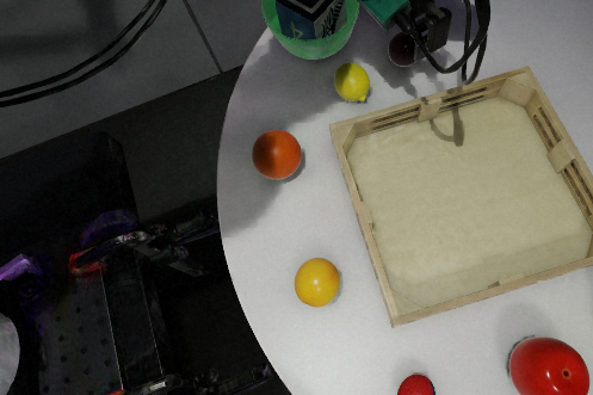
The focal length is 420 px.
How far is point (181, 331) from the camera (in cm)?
128.8
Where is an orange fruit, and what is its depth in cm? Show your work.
Location: (273, 150)
Edges: (251, 154), (301, 154)
Size in pixels = 301 - 251 = 50 px
True size ≈ 6.9 cm
Distance = focal length × true size / size in pixels = 420 × 6.9 / 50 = 58.0 cm
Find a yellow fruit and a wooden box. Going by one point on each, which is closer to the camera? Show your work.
Yellow fruit: pixel (316, 281), depth ≈ 51.0 cm
Wooden box: pixel (471, 229), depth ≈ 57.3 cm
Depths: 51.0 < 57.3
Closer: yellow fruit
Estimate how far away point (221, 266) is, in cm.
135.2
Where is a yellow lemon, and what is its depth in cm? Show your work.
Location: (353, 75)
Edges: (351, 63), (351, 101)
Size in pixels = 101 - 63 = 38 px
True size ≈ 5.6 cm
Distance = focal length × true size / size in pixels = 420 × 5.6 / 38 = 61.9 cm
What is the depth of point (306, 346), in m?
0.539
